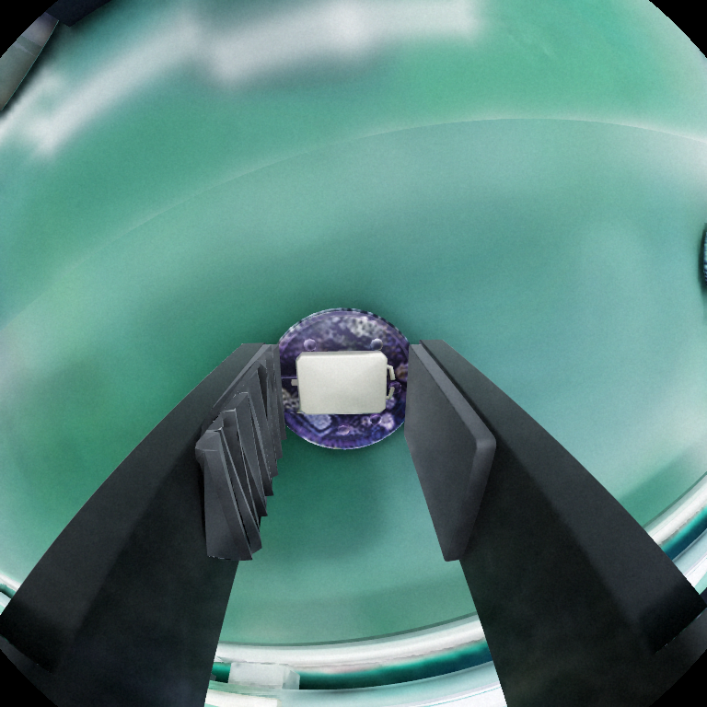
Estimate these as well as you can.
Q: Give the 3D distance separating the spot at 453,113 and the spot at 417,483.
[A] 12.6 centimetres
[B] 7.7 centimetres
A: A
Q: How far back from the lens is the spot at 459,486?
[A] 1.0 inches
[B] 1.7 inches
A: B
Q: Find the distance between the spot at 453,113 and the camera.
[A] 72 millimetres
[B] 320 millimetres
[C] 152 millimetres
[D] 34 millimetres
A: A
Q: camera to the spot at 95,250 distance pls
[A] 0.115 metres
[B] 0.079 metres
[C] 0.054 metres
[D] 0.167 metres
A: B
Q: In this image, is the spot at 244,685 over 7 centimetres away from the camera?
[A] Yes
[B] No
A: A
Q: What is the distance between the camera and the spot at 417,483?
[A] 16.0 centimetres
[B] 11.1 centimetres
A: B
